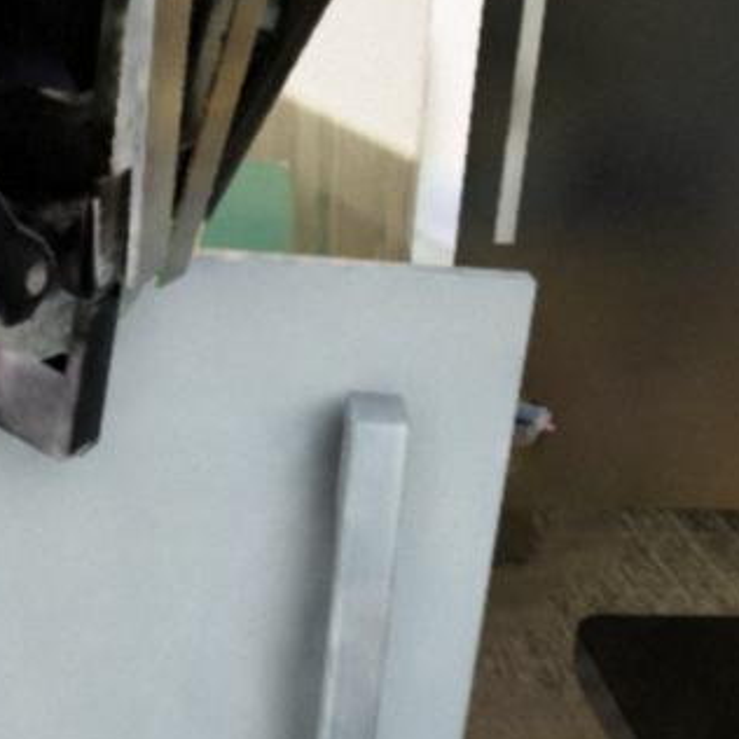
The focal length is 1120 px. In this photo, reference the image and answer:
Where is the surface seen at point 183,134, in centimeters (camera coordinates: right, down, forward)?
(-3.0, -3.7, 18.2)

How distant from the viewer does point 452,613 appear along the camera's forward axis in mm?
272

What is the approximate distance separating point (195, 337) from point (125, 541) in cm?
5.3

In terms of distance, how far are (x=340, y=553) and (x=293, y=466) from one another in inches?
1.11

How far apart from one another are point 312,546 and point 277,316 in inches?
2.22

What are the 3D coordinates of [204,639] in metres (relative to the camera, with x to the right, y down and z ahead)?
(-0.041, 0.067, 0.270)

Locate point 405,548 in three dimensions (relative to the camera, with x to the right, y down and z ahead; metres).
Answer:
(0.009, 0.043, 0.266)

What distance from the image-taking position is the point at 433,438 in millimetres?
257

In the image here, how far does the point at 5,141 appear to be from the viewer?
175 mm

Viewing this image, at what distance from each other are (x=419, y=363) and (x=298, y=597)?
0.214ft

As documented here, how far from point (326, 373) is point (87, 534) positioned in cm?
6.9

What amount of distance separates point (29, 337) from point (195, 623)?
10.9 cm

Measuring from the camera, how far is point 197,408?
0.252m

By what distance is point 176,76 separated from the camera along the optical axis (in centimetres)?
16.7

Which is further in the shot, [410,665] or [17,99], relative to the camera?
[410,665]

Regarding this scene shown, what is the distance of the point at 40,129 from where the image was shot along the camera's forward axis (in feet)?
0.562

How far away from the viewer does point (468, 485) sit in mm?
262

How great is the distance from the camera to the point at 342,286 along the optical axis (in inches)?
9.66

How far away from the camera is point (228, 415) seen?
253 mm
